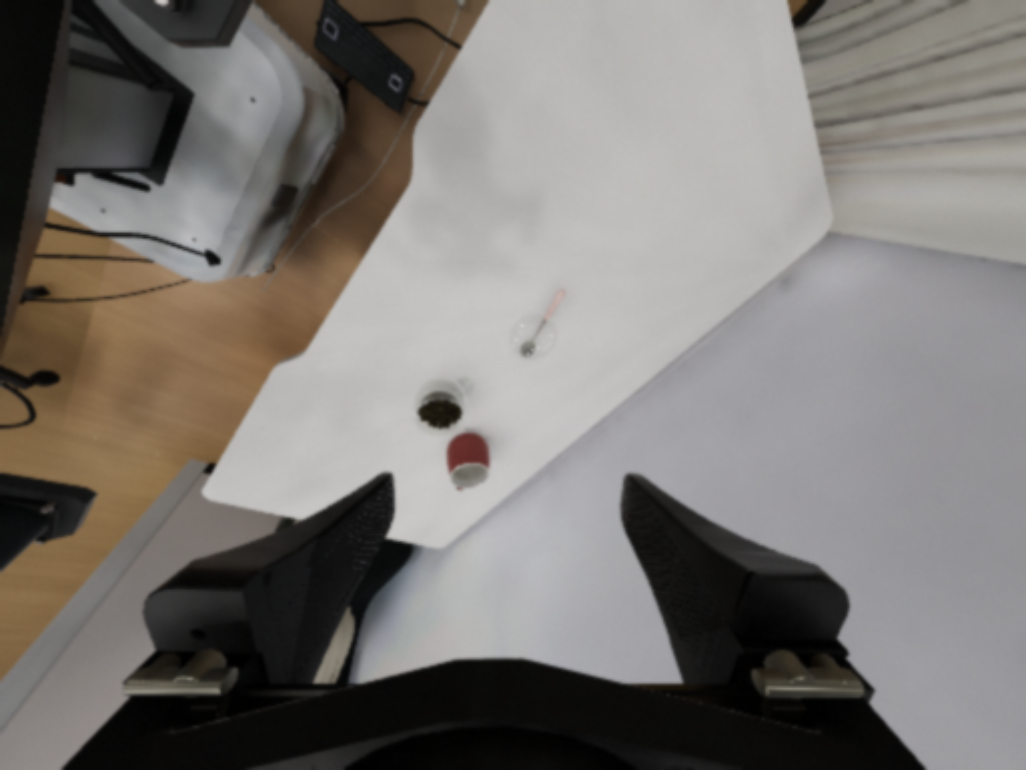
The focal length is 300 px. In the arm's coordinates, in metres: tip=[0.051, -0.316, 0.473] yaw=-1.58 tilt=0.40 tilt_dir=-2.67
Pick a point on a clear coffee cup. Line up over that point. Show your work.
Clear coffee cup: pixel (457, 394)
Where the gripper would land: (461, 264)
Gap right in the image: about -0.028 m
Gap up in the image: about -0.197 m
Image right, in the arm's axes = (cos(yaw), sin(yaw)) = (cos(-1.58), sin(-1.58)) = (-0.009, -1.000)
Image up, in the arm's axes = (-sin(yaw), cos(yaw)) = (1.000, -0.009)
Move = gap right * image right + gap up * image up = -0.028 * (-0.009, -1.000) + (-0.197) * (1.000, -0.009) = (-0.197, 0.030) m
New position = tip + move = (0.051, -0.316) + (-0.197, 0.030) = (-0.146, -0.286) m
Distance to move = sqrt((-0.197)^2 + 0.030^2) = 0.199 m
Lined up before the move (within 0.02 m)? 0.199 >= 0.02, so no
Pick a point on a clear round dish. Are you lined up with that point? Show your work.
Clear round dish: pixel (548, 343)
Where the gripper would land: (461, 264)
Gap right in the image: about 0.147 m
Gap up in the image: about -0.149 m
Image right, in the arm's axes = (cos(yaw), sin(yaw)) = (cos(-1.58), sin(-1.58)) = (-0.009, -1.000)
Image up, in the arm's axes = (-sin(yaw), cos(yaw)) = (1.000, -0.009)
Move = gap right * image right + gap up * image up = 0.147 * (-0.009, -1.000) + (-0.149) * (1.000, -0.009) = (-0.150, -0.146) m
New position = tip + move = (0.051, -0.316) + (-0.150, -0.146) = (-0.099, -0.462) m
Distance to move = sqrt((-0.150)^2 + (-0.146)^2) = 0.209 m
Lined up (within 0.02 m)? 0.209 >= 0.02, so no
